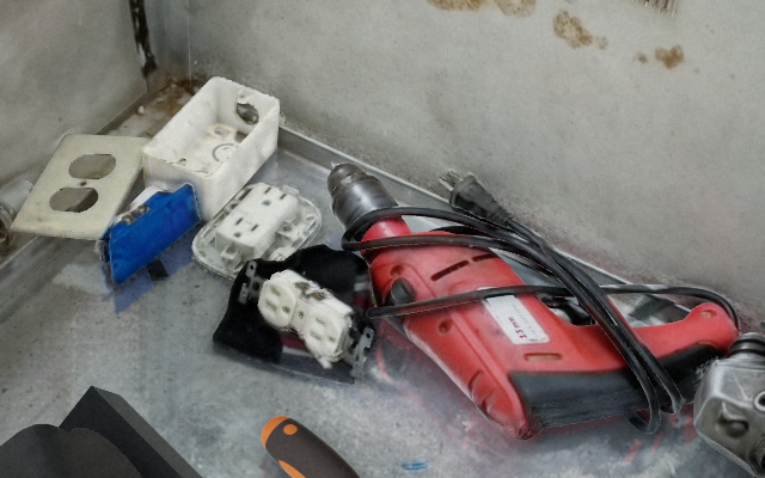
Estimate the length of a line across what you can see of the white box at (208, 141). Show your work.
Real size: about 7.3 cm
Edge pixels: (178, 112), (248, 179)
Size in pixels = sqrt((248 - 178)^2 + (179 - 112)^2) = 97 px
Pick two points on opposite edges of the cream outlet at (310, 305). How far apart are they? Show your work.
Real size: about 3.6 cm
Edge pixels: (296, 331), (322, 285)
Size in pixels = sqrt((322 - 296)^2 + (331 - 285)^2) = 53 px
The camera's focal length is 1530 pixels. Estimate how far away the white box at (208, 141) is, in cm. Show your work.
Depth = focal length * real size / size in pixels = 1530 * 7.3 / 97 = 115.1 cm
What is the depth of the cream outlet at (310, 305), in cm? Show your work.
Depth = focal length * real size / size in pixels = 1530 * 3.6 / 53 = 103.9 cm
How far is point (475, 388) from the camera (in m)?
0.989
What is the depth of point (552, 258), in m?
1.036
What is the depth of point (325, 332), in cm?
102.7
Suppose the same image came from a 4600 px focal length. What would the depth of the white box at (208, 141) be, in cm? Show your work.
Depth = focal length * real size / size in pixels = 4600 * 7.3 / 97 = 346.2 cm
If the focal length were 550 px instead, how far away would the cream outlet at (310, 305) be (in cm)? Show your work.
Depth = focal length * real size / size in pixels = 550 * 3.6 / 53 = 37.4 cm
